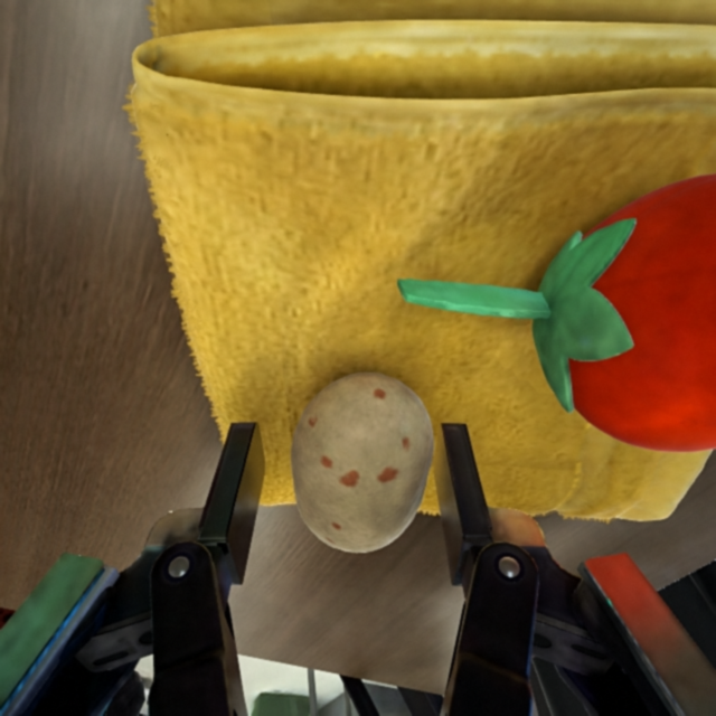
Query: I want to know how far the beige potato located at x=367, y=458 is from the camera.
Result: Somewhere near 10.5 centimeters.
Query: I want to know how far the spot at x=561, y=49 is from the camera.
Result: Somewhere near 8.7 centimeters.
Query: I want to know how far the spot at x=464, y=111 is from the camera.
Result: Somewhere near 8.2 centimeters.
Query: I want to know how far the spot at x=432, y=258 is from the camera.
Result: Somewhere near 10.8 centimeters.
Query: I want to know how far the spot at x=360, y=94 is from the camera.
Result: Somewhere near 8.5 centimeters.
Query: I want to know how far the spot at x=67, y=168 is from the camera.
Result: Somewhere near 12.3 centimeters.
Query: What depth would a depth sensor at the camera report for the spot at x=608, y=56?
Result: Around 9.0 centimeters.
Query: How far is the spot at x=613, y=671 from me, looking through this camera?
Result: Looks like 9.7 centimeters.
